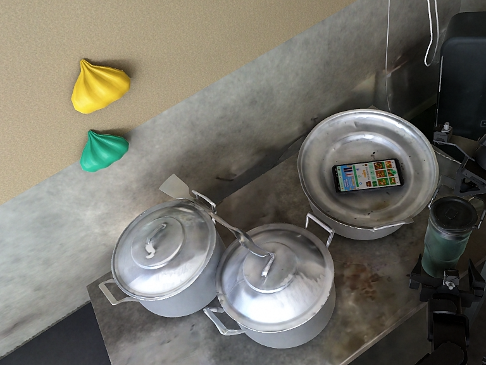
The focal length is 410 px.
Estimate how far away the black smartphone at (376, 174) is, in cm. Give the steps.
Actual span ~ 16.9 cm
Opposite edges: (333, 180), (401, 172)
Apparent span = sqrt((401 - 333)**2 + (180 - 172)**2) = 68 px
Distance = focal length * actual span / apparent span = 410 * 16.9 / 68 = 101.9 cm
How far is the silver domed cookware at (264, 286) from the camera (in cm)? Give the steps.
Actual span ~ 26.6 cm
Opposite edges: (233, 318), (316, 235)
Apparent span = sqrt((316 - 233)**2 + (318 - 235)**2) = 117 px
Distance = focal length * actual span / apparent span = 410 * 26.6 / 117 = 93.2 cm
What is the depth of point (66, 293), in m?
1.33
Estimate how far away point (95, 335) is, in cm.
130.5
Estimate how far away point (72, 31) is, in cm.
87.6
